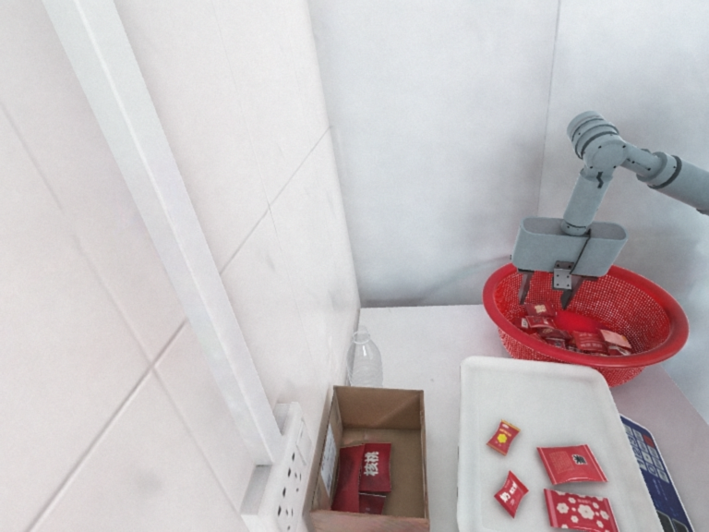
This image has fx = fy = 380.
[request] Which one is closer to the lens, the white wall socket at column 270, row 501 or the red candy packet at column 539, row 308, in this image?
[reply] The white wall socket
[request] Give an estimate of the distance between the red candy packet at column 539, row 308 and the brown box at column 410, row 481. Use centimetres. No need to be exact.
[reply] 51 cm
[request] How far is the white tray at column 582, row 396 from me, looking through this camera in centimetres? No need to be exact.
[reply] 59 cm
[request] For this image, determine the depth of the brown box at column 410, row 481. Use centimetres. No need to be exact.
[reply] 60 cm
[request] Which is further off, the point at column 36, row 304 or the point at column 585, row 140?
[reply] The point at column 585, row 140
